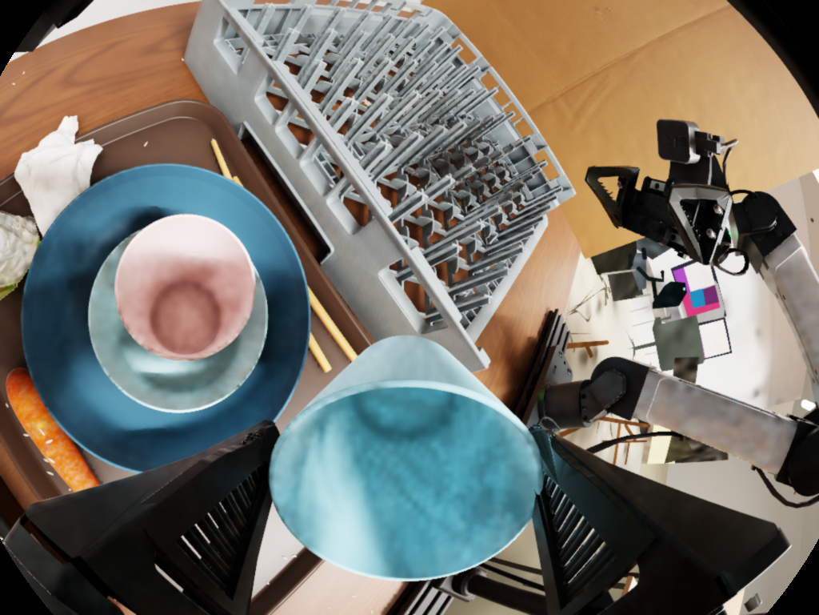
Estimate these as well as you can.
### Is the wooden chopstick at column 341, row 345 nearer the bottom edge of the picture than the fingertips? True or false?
False.

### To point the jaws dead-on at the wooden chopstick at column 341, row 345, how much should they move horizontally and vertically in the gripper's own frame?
The in-plane displacement from the gripper axis to the wooden chopstick at column 341, row 345 amounts to 59 mm left and 55 mm down.

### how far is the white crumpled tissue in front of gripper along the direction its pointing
77 mm from the fingertips.

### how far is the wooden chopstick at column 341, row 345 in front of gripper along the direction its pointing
174 mm from the fingertips.

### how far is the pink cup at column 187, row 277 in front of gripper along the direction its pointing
115 mm from the fingertips.

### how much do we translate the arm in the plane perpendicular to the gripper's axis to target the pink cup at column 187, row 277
Move 159 mm left and 23 mm up to align with the pink cup at column 187, row 277.

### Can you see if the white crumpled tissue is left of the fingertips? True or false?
true

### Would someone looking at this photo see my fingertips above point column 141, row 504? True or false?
True.

